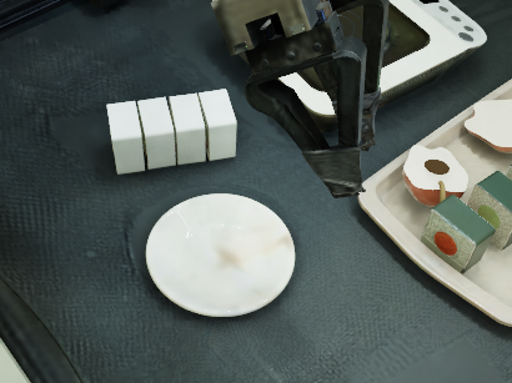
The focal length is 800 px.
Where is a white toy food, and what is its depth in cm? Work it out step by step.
Position in the image: (425, 176)
Edges: (403, 173), (468, 180)
Size in the image = sqrt((468 - 403)^2 + (180 - 173)^2) = 65 px
Actual size: about 4.5 cm
Depth = focal length * actual size / size in the image = 800 * 4.5 / 65 = 55.4 cm
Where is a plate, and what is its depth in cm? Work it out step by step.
Position in the image: (191, 266)
Edges: (146, 255), (294, 255)
Size in the image = 294 - 146 = 148 px
Actual size: about 9.9 cm
Depth = focal length * actual size / size in the image = 800 * 9.9 / 148 = 53.5 cm
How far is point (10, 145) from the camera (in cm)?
61.1
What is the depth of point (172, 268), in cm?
53.7
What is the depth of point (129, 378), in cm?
49.7
